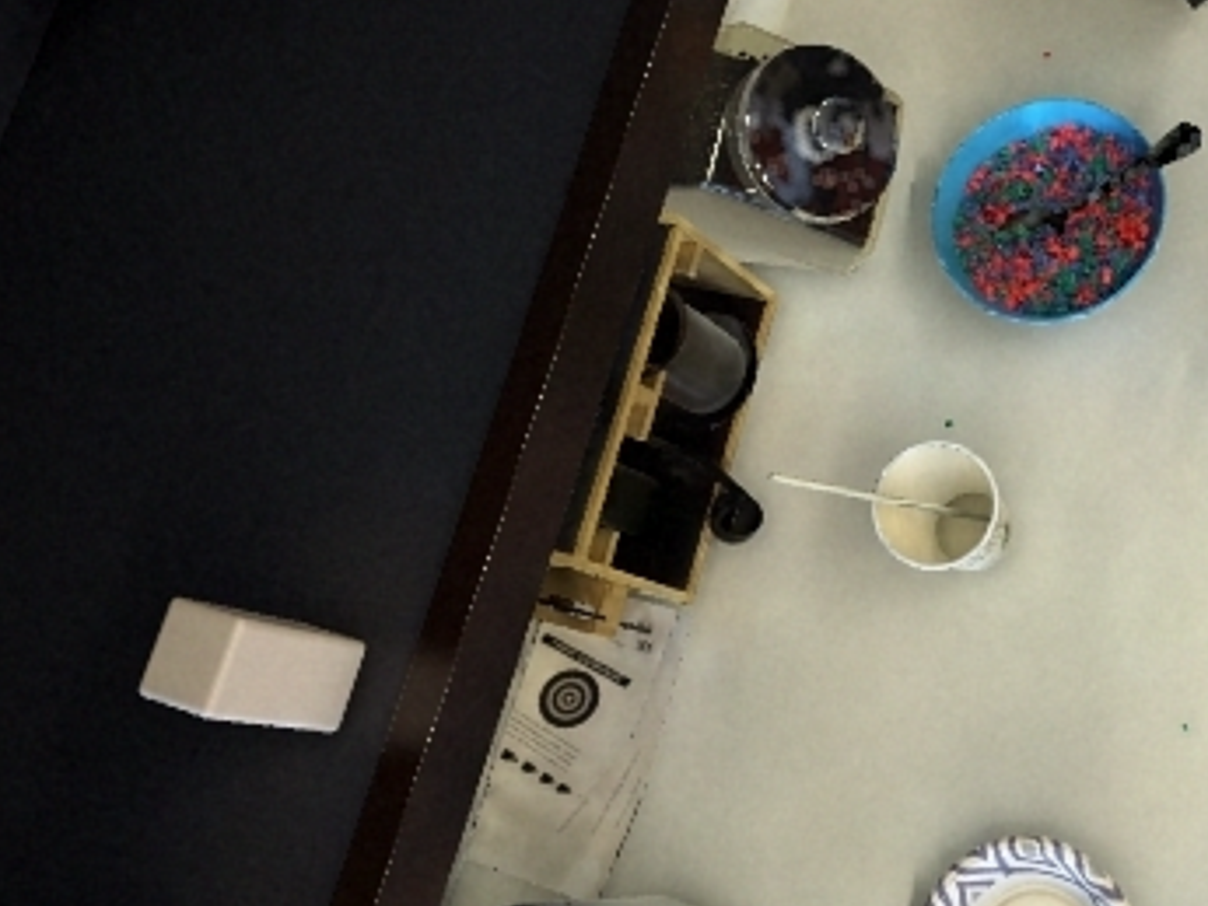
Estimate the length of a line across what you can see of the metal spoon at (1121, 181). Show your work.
True span ≈ 14.9 cm
Opposite edges: (1030, 230), (1200, 140)
Apparent span = √((1200 - 1030)² + (230 - 140)²) = 192 px
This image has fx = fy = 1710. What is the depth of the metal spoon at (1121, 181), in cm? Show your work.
Depth = focal length × true span / apparent span = 1710 × 14.9 / 192 = 132.7 cm
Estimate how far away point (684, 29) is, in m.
0.730
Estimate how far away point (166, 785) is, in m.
0.683
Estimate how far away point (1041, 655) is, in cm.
122.2
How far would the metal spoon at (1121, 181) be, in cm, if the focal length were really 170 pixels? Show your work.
Depth = focal length × true span / apparent span = 170 × 14.9 / 192 = 13.2 cm
